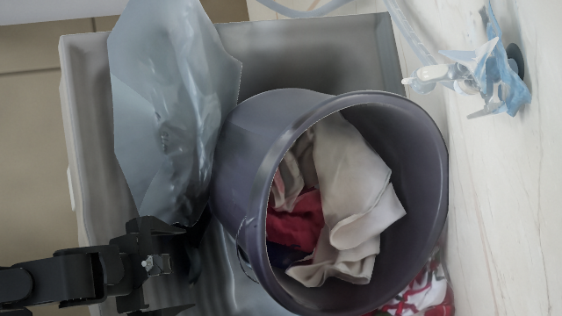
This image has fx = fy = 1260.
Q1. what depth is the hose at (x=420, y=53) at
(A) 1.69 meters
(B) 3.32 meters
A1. A

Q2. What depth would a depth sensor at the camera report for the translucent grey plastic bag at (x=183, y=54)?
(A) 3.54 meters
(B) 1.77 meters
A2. B

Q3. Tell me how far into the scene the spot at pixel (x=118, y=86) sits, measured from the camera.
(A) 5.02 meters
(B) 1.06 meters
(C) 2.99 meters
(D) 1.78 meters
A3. D

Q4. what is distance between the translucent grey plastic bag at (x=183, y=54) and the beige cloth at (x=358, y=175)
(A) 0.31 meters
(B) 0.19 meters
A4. A

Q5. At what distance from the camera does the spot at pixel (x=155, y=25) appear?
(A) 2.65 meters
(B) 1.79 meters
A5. B

